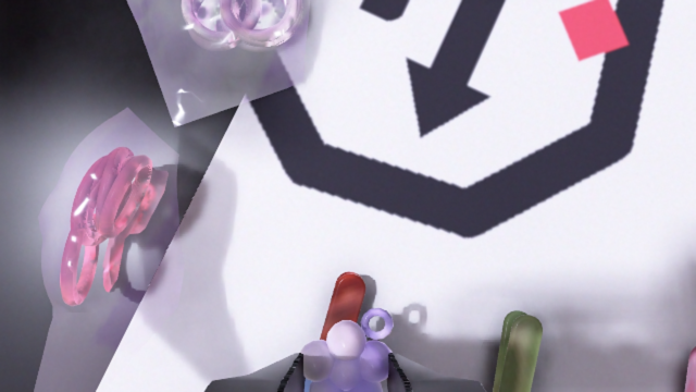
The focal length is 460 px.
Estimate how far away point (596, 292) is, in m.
0.144
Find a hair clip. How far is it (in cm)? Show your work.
Position in the image: (519, 368)
Edges: (499, 350), (537, 356)
Apparent size = sqrt((537 - 499)^2 + (356 - 350)^2) = 38 px
True size: about 1.1 cm
Distance from the camera = focal length * true size / apparent size = 460 * 1.1 / 38 = 13.3 cm
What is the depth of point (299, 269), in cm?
14.1
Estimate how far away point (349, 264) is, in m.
0.142
